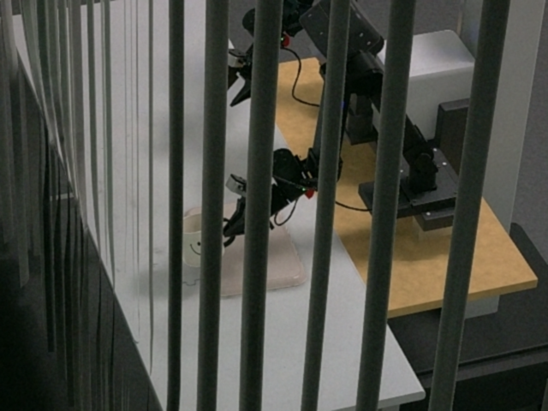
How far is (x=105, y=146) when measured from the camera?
386.4cm

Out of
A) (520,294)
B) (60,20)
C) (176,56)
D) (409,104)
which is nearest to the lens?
(176,56)

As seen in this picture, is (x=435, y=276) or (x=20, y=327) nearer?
(x=435, y=276)

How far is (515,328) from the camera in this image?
476.9cm

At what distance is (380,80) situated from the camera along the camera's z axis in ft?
12.876

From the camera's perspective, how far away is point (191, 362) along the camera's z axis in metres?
3.913

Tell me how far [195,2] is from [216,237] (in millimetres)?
1992

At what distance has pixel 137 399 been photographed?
4.889m

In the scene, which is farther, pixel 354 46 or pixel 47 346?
pixel 47 346

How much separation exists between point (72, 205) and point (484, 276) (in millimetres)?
1471

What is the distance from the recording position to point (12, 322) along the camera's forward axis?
16.712ft

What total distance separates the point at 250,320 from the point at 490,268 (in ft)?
4.662

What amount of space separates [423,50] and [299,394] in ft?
2.988

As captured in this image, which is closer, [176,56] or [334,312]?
[176,56]

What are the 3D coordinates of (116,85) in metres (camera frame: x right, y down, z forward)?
(-0.387, -0.294, 4.655)

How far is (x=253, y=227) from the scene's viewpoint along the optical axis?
9.126ft

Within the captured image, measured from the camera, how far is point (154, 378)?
3.872 m

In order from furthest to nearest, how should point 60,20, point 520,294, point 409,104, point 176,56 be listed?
point 520,294 → point 409,104 → point 60,20 → point 176,56

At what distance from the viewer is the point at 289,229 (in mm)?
4255

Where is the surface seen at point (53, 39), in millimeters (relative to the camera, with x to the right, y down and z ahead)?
(-482, -362, 4158)

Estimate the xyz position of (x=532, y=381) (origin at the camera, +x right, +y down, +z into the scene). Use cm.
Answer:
(64.3, 43.8, 473.5)

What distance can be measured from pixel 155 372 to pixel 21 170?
1201mm

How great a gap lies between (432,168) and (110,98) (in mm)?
793
